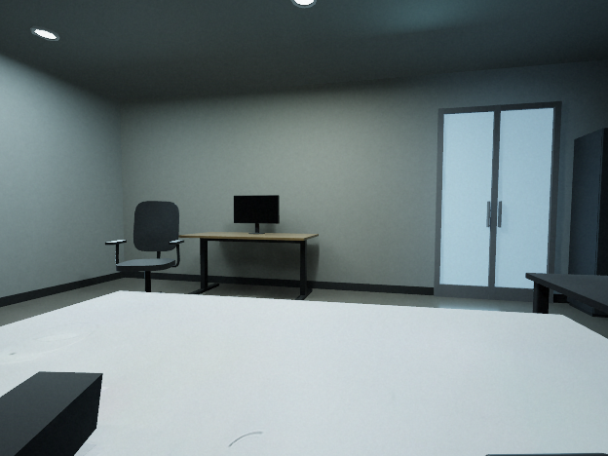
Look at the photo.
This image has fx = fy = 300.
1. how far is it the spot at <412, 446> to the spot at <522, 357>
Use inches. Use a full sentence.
The Euclidean distance from the spot at <412, 446> to the spot at <522, 357> measures 12.4 inches.
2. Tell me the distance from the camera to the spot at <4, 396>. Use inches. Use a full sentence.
The camera sees the spot at <4, 396> at a depth of 4.7 inches.
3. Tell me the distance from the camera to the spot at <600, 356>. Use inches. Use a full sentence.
From where the picture was taken, the spot at <600, 356> is about 18.9 inches away.
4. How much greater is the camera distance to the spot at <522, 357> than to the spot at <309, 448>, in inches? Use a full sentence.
From the viewpoint, the spot at <522, 357> is farther than the spot at <309, 448> by approximately 7.0 inches.
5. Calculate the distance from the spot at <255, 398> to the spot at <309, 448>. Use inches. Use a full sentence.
distance from the spot at <255, 398> to the spot at <309, 448> is roughly 4.4 inches
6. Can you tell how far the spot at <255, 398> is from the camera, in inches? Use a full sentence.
The spot at <255, 398> has a depth from the camera of 15.6 inches.
